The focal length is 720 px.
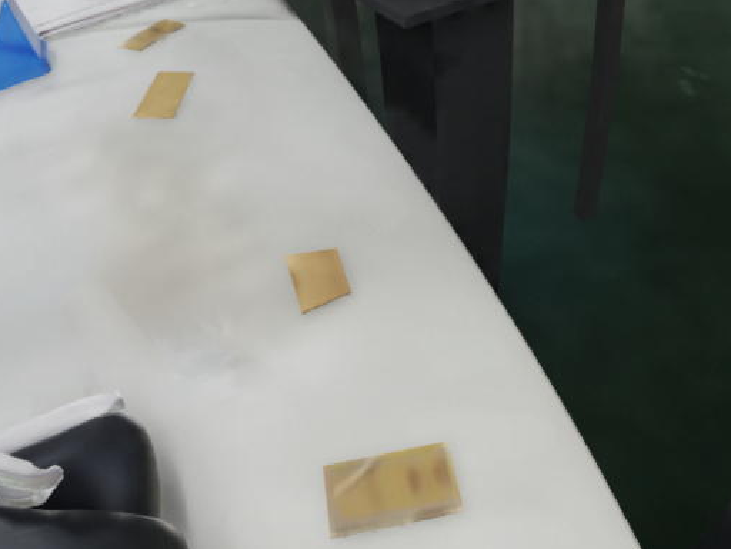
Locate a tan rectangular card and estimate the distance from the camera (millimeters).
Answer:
(170,89), 621 millimeters

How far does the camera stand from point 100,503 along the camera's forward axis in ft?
0.961

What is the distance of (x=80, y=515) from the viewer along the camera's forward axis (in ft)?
0.797

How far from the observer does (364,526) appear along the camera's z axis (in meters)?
0.325

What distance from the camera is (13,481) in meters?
0.238

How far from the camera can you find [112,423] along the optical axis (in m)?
0.324

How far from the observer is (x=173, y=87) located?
622 millimetres

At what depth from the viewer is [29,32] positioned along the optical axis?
2.234ft

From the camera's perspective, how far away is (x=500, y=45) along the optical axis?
80.0 cm
